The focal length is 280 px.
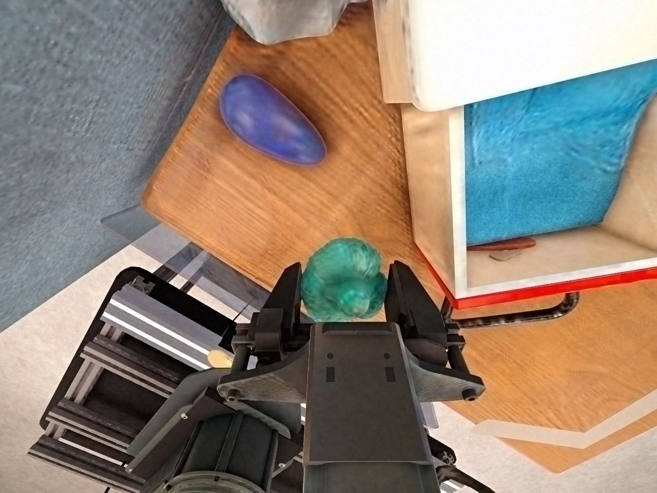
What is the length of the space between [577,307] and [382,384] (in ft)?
0.96

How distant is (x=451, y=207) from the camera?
0.14 metres

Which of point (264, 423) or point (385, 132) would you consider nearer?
point (385, 132)

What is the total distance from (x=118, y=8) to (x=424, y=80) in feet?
0.44

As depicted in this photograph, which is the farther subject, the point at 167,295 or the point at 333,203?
the point at 167,295

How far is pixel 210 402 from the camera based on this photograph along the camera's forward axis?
29.1 centimetres

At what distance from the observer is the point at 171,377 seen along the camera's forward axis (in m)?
0.33

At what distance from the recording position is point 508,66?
0.10 metres

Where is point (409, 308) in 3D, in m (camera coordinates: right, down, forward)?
(0.036, 0.028, 0.123)

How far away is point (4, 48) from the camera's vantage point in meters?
0.09

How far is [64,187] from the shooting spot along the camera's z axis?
163mm

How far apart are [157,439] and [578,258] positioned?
43.6cm

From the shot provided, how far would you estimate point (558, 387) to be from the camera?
0.997 feet

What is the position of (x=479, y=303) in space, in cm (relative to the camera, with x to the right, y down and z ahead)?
(8.7, 3.3, 15.9)

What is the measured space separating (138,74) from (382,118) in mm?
153

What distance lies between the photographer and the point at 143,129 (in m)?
0.20

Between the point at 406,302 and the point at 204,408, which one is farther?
the point at 204,408

